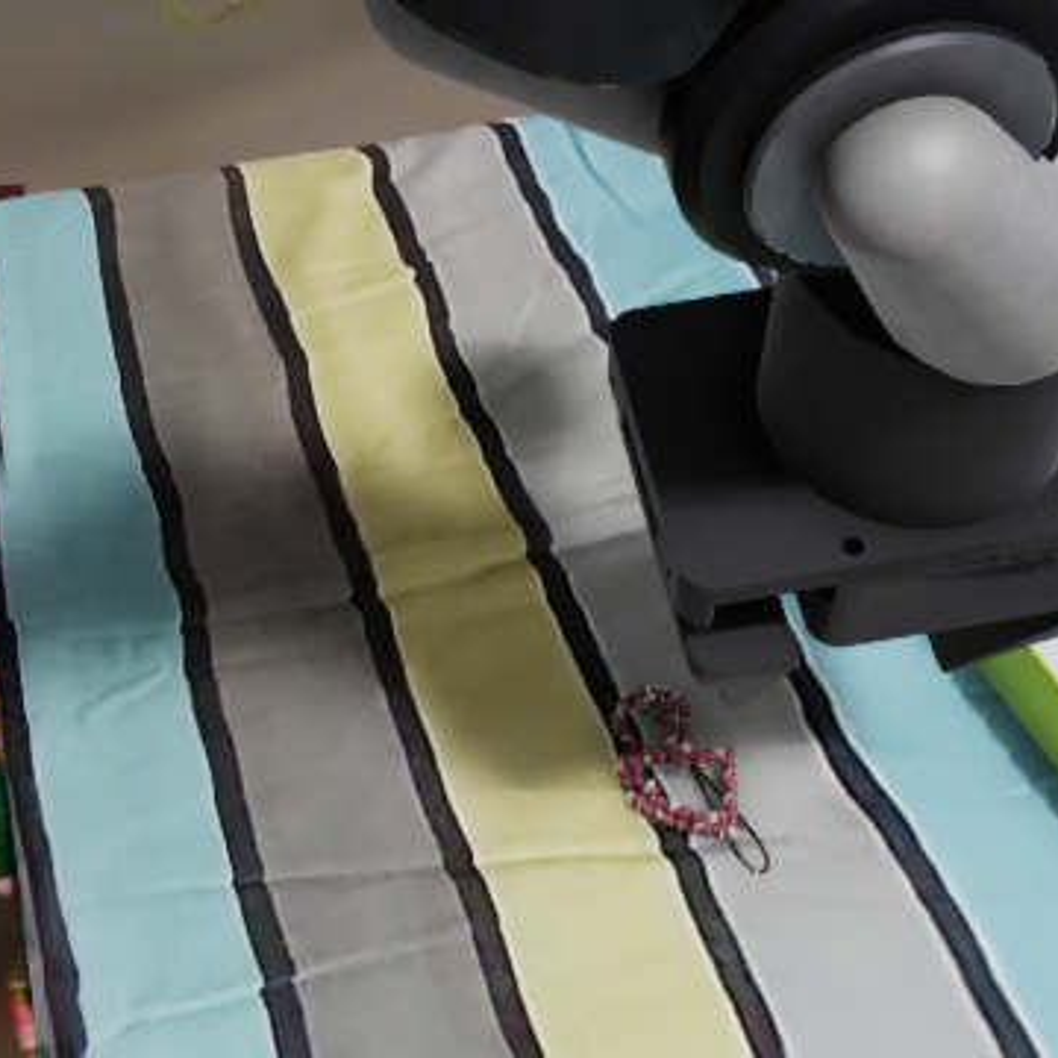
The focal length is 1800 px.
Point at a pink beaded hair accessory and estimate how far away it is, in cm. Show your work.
Location: (686, 759)
Endpoints: (614, 708), (769, 863)
Span in pixels = sqrt((769 - 614)^2 + (863 - 708)^2) = 219 px
Real span ≈ 5.7 cm
Distance from the camera = focal length * real span / span in pixels = 1800 * 5.7 / 219 = 46.8 cm
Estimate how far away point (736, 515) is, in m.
0.32
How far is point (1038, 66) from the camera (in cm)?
22.7
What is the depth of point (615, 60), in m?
0.21
